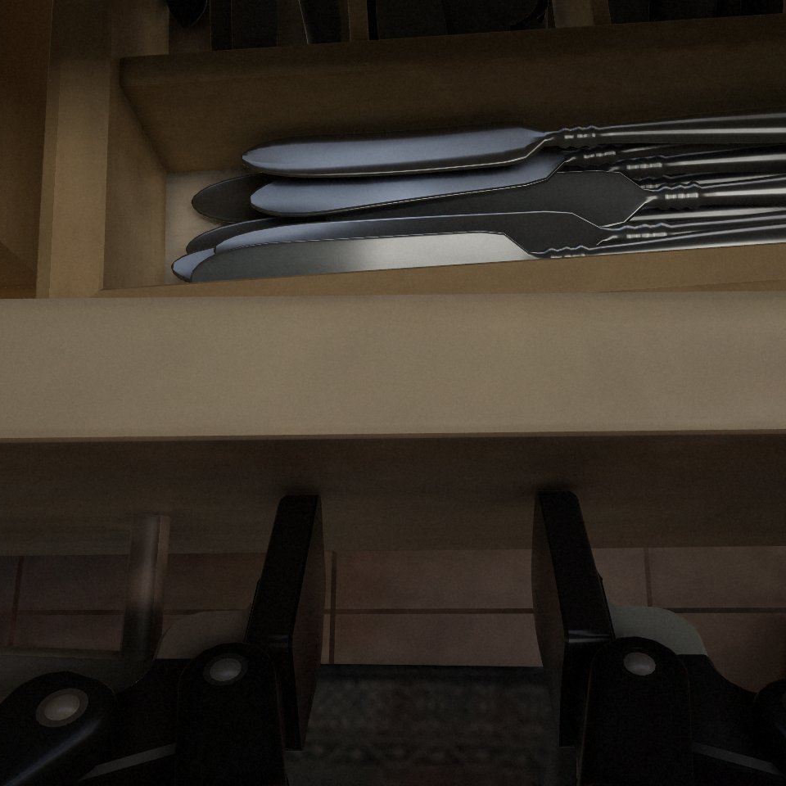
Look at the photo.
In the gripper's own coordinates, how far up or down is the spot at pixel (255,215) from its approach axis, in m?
up by 0.020 m
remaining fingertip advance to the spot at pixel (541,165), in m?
0.127 m
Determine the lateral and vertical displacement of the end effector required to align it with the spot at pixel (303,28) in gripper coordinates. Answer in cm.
left by 4.2 cm and up by 6.9 cm
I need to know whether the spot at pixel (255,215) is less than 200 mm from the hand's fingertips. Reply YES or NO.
YES
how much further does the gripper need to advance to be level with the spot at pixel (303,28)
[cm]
18.6 cm
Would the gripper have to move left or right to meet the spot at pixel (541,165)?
right
